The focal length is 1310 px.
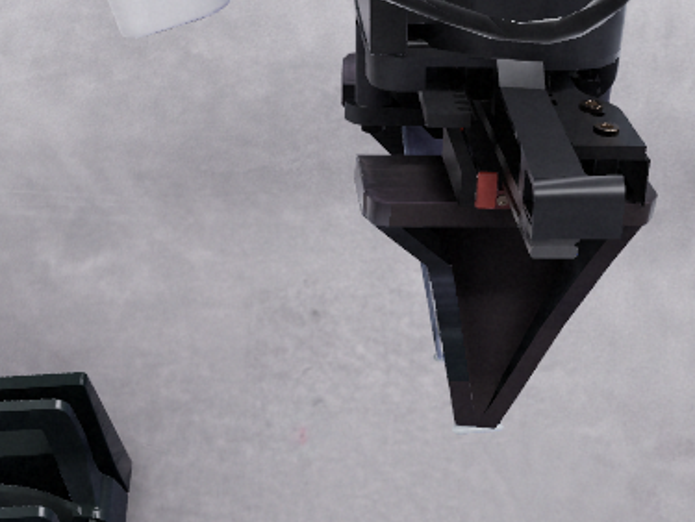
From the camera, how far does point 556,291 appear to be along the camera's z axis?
30.2 centimetres

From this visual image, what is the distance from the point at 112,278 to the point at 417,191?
41.9 centimetres

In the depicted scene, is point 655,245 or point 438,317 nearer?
point 438,317

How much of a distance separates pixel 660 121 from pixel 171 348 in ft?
0.933

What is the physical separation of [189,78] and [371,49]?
0.494m

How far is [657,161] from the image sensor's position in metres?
0.679

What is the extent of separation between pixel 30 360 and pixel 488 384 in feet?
1.217

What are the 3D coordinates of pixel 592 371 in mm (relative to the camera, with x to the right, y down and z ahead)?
(113, 51, 603)

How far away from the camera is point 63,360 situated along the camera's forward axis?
0.639 metres

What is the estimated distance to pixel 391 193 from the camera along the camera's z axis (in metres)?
0.271

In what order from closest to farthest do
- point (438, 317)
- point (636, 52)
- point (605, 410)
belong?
point (438, 317), point (605, 410), point (636, 52)

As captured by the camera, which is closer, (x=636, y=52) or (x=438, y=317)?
(x=438, y=317)

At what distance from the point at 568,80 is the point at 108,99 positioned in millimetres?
493

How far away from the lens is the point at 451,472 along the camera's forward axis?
1.895ft

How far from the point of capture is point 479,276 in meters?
0.304

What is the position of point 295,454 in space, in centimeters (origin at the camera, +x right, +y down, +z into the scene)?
(-2.3, 8.8, 59.2)

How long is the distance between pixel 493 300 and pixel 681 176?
0.391 meters

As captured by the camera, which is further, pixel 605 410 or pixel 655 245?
pixel 655 245

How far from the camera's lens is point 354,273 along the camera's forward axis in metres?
0.654

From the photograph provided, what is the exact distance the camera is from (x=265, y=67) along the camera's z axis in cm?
75.4

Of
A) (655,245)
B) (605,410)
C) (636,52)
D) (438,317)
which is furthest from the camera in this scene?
(636,52)

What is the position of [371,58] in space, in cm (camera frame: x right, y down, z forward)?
(0.5, -4.3, 27.8)

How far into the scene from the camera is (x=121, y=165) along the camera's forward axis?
28.23 inches
